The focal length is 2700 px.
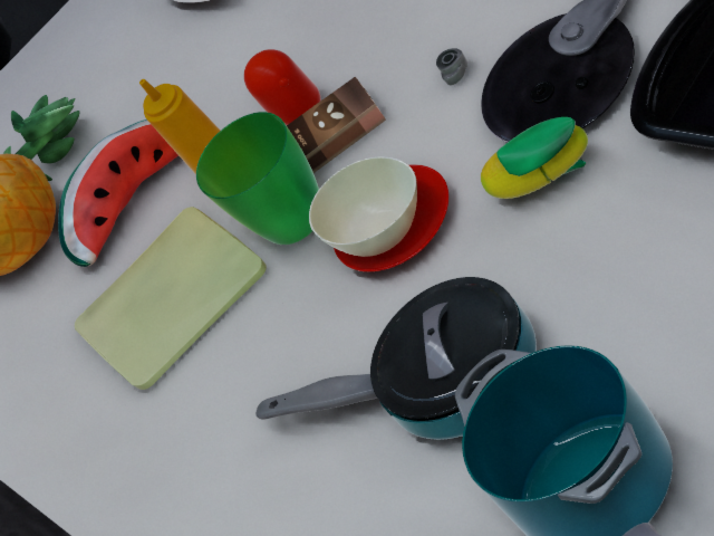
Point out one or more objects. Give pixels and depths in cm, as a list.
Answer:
- watermelon slice (113, 175): 208.8 cm
- small toy corn cob (555, 151): 185.8 cm
- small brown box (348, 120): 201.8 cm
- green cup (279, 199): 194.7 cm
- orange pineapple (32, 192): 211.8 cm
- light green rectangular slab (175, 307): 200.2 cm

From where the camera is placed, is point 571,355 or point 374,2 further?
point 374,2

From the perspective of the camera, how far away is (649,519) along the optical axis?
166.0 cm

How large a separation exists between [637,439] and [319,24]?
620mm

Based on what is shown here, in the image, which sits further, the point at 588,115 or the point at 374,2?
the point at 374,2

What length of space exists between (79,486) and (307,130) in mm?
319

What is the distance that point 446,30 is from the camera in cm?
205.4

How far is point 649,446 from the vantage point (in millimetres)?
1647

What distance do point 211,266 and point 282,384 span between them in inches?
5.64

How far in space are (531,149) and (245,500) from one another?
312 mm

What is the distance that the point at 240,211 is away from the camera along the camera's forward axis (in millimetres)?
1950

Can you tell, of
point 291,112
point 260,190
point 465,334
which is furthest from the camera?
point 291,112

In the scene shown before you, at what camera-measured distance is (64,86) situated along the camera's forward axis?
2.26 m

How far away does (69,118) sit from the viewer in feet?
7.23

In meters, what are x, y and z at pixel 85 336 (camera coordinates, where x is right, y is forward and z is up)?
(-0.205, 2.034, -0.052)

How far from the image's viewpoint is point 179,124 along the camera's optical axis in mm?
2024

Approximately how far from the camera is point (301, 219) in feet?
6.47

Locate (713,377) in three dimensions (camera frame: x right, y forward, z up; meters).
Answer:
(0.226, 1.712, -0.070)
